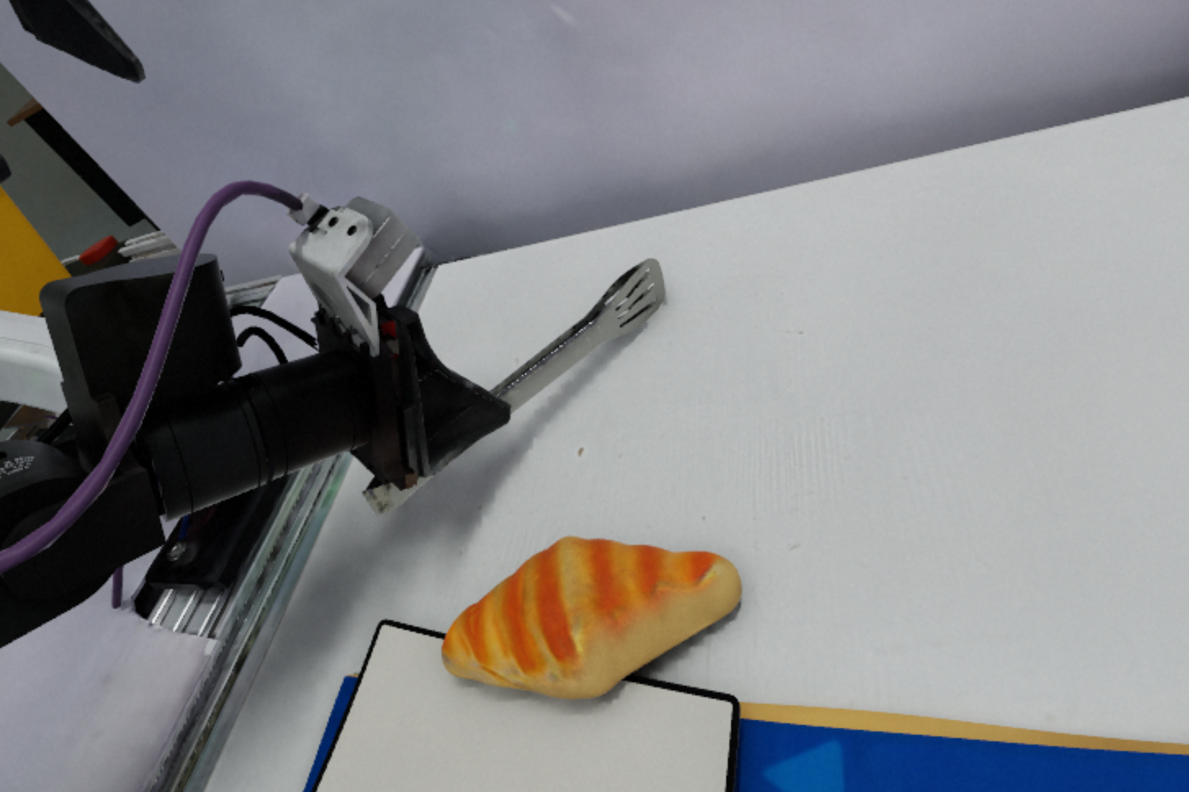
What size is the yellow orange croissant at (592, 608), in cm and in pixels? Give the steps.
Physical size ≈ 12.3 cm
Edges: (479, 681), (682, 551)
Size in pixels = √((682 − 479)² + (681 − 551)²) = 241 px
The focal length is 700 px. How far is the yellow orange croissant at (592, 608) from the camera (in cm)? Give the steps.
Depth = focal length × physical size / size in pixels = 700 × 12.3 / 241 = 35.7 cm
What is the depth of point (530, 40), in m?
0.599
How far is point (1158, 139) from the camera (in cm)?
46.0
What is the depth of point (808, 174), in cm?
63.0
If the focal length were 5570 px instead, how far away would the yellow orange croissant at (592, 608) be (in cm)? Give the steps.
Depth = focal length × physical size / size in pixels = 5570 × 12.3 / 241 = 284.3 cm
